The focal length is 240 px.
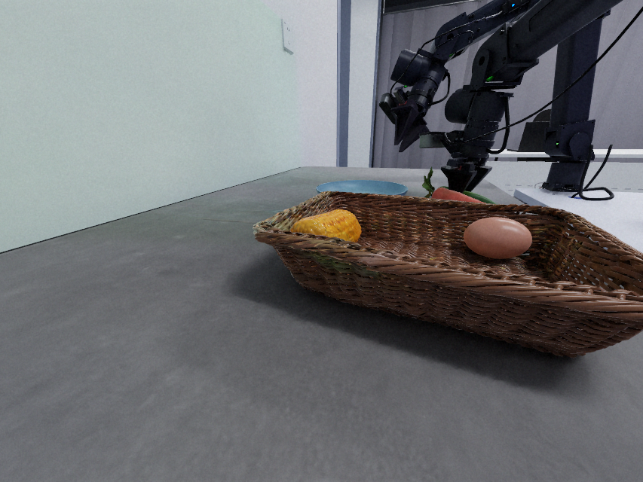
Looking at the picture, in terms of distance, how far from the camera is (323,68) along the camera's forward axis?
53.26 inches

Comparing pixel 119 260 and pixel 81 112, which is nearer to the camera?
pixel 119 260

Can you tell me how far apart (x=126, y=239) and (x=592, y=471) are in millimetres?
514

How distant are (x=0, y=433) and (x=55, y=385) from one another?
0.03 m

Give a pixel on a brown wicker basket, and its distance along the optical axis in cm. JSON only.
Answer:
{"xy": [473, 284], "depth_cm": 13.3}

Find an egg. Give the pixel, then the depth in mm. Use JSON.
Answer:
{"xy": [502, 231], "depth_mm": 235}

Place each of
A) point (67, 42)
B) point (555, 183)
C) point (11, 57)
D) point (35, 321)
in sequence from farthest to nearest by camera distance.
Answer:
point (555, 183)
point (67, 42)
point (11, 57)
point (35, 321)

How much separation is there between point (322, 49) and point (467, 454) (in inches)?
65.25

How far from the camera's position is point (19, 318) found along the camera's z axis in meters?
0.21

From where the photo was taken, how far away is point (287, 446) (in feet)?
0.39

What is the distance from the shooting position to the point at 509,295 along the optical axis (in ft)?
0.42

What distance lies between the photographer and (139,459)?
0.12 m

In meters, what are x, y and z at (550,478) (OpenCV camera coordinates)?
(0.103, 0.107, 0.105)

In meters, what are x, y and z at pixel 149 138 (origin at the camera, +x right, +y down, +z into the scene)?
(-0.363, -0.217, 0.509)

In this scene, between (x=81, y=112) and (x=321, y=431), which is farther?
(x=81, y=112)

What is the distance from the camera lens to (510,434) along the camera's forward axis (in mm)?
121

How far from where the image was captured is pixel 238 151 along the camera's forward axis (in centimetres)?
77.1

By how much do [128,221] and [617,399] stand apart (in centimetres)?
64.3

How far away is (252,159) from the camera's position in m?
0.84
